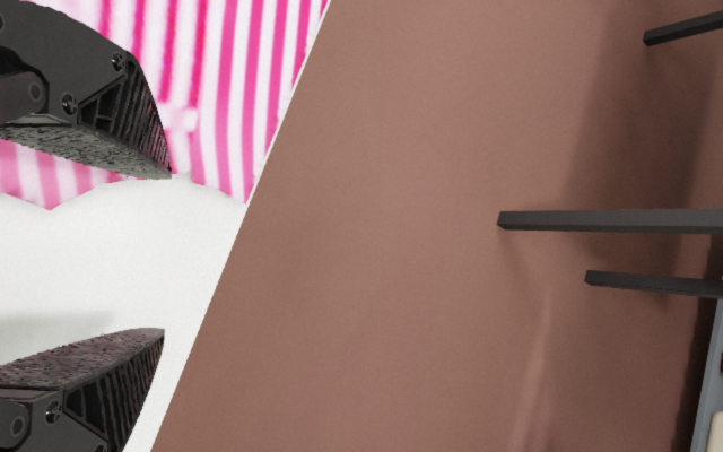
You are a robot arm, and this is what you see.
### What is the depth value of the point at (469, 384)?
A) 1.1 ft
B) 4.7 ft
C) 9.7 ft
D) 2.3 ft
B) 4.7 ft

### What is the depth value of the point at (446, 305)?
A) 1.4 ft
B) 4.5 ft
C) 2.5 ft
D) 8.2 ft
B) 4.5 ft

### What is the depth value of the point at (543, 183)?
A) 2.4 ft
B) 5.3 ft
B) 5.3 ft

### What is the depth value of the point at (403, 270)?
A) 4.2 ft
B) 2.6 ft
A) 4.2 ft

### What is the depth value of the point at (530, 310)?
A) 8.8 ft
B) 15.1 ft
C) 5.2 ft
C) 5.2 ft

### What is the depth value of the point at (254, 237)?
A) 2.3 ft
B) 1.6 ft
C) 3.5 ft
C) 3.5 ft

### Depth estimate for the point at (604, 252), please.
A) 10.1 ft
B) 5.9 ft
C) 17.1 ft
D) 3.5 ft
B) 5.9 ft

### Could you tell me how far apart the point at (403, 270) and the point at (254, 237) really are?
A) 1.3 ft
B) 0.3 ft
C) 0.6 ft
A) 1.3 ft

